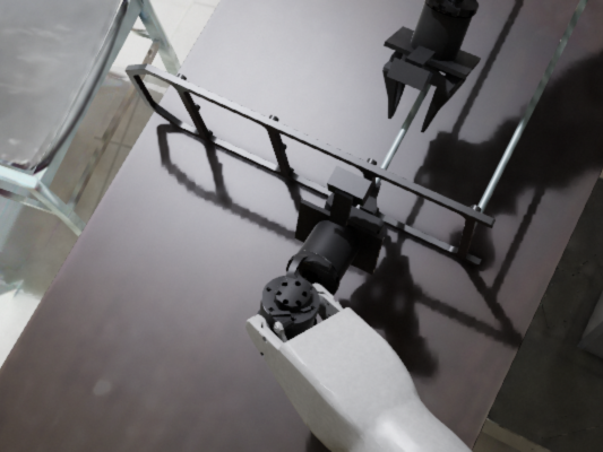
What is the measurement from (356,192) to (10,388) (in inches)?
21.40

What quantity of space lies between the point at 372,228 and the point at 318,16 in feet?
1.354

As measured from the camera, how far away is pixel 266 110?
1234 mm

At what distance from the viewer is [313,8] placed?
127.5 centimetres

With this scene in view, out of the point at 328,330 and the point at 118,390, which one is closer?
the point at 328,330

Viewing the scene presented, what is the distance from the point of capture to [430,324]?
1124mm

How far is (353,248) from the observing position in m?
0.997

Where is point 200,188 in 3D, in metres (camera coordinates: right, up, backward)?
(-0.137, 0.051, -1.209)

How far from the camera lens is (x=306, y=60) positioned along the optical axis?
1251mm

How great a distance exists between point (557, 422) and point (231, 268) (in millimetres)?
707

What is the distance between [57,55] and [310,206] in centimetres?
87.8

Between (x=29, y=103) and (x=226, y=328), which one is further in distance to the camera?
(x=29, y=103)

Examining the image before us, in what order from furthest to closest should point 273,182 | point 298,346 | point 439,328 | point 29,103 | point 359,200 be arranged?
point 29,103, point 273,182, point 439,328, point 359,200, point 298,346

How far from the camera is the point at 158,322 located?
3.799ft

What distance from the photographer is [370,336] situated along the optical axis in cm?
89.1

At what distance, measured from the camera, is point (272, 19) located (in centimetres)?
127.6

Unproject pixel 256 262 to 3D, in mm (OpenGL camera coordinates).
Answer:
(-59, -48, -1170)

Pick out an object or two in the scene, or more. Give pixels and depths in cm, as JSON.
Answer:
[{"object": "grey chair", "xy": [33, 75], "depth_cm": 167.7}, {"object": "grey metal rod", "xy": [396, 144], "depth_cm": 110.1}]
